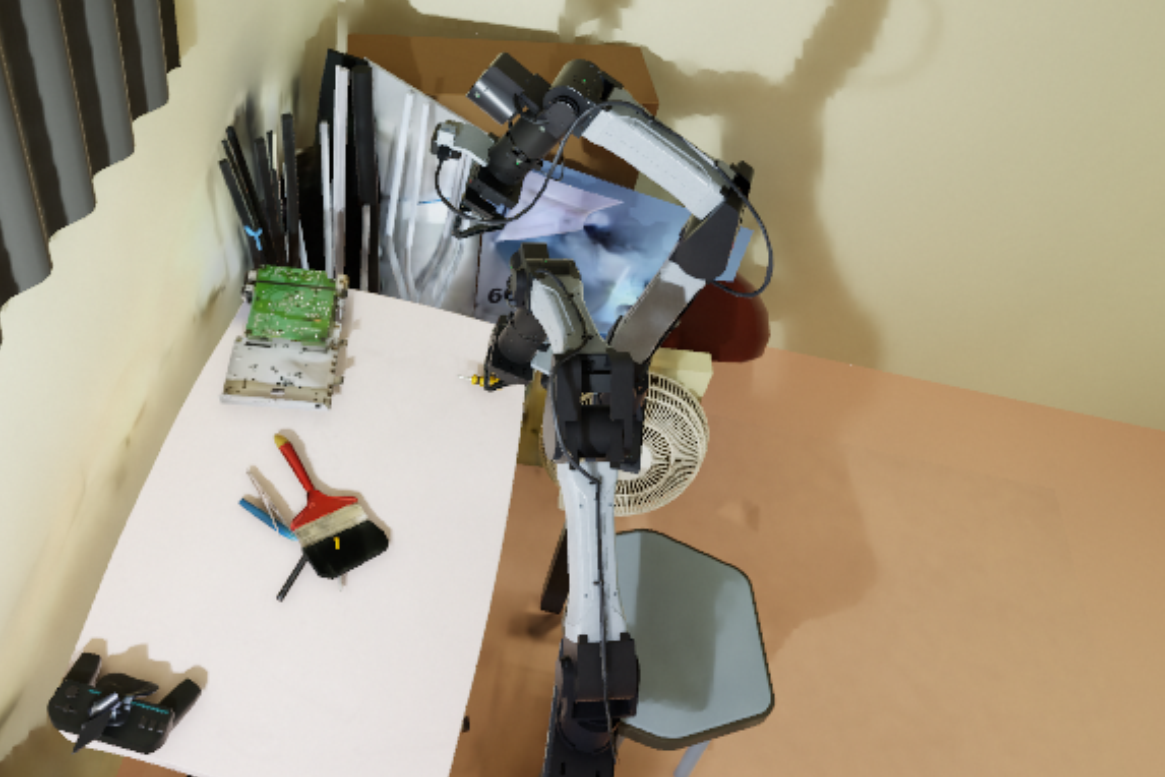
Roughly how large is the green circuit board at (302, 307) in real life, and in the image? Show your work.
True size ≈ 12.3 cm
Endpoints: (252, 299), (331, 312)
Size in pixels = √((331 − 252)² + (312 − 299)²) = 80 px
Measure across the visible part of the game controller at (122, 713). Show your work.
True size ≈ 14.0 cm
Endpoints: (52, 695), (174, 727)
Size in pixels = √((174 − 52)² + (727 − 695)²) = 126 px
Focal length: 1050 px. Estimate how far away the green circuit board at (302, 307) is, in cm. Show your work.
Distance from the camera = focal length × true size ÷ size in pixels = 1050 × 12.3 ÷ 80 = 161.4 cm
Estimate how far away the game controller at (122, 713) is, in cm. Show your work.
Distance from the camera = focal length × true size ÷ size in pixels = 1050 × 14.0 ÷ 126 = 116.7 cm
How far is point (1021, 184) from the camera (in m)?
2.109
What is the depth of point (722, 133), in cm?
216.3
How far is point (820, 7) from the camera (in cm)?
193.4
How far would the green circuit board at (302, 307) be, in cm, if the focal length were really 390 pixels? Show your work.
Distance from the camera = focal length × true size ÷ size in pixels = 390 × 12.3 ÷ 80 = 60.0 cm
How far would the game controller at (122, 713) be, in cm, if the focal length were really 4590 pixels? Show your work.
Distance from the camera = focal length × true size ÷ size in pixels = 4590 × 14.0 ÷ 126 = 510.0 cm
